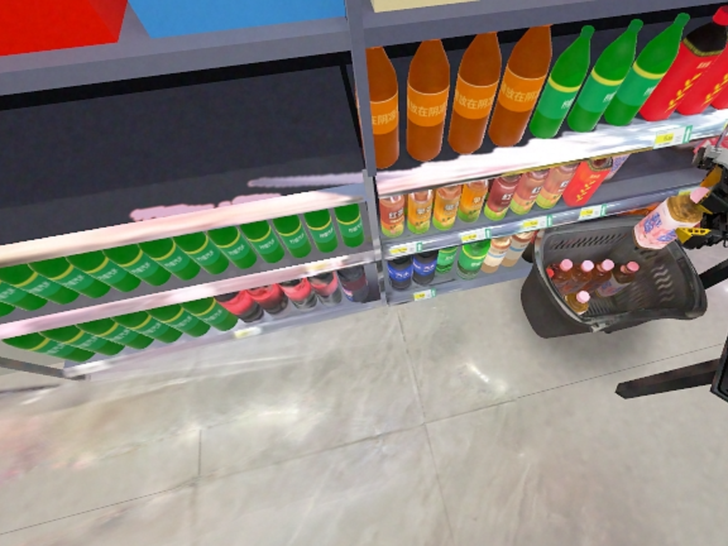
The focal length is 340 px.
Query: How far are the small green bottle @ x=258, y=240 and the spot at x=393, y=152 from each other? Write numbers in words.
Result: forty-one centimetres
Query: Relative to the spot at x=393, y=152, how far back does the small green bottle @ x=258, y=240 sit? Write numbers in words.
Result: eighteen centimetres
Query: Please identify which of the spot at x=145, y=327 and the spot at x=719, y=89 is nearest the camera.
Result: the spot at x=719, y=89
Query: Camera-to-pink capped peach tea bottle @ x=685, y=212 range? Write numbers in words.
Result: seventy-three centimetres
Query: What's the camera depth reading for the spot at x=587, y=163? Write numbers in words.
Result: eighty-six centimetres
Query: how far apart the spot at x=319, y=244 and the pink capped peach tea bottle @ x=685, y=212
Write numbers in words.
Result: ninety-five centimetres
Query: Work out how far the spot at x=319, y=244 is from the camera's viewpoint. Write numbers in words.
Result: ninety-six centimetres
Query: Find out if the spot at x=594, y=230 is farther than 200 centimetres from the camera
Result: no
